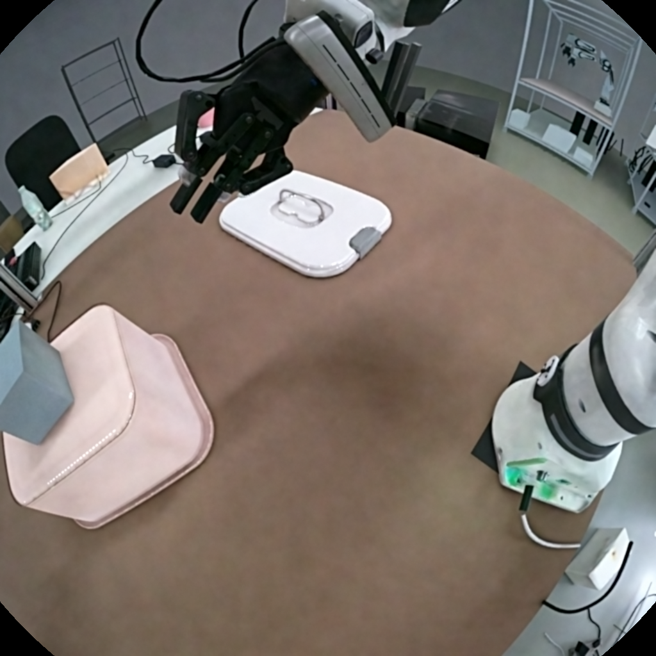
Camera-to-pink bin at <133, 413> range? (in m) 0.235 meters.
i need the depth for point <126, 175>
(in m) 0.821 meters.
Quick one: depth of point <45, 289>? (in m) 0.538 meters.
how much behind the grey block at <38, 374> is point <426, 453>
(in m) 0.139 meters.
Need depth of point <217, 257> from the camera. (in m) 0.520 meters.
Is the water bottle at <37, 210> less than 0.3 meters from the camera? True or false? False.
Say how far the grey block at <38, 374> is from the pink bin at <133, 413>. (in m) 0.118 meters.
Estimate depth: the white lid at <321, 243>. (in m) 0.494 meters.
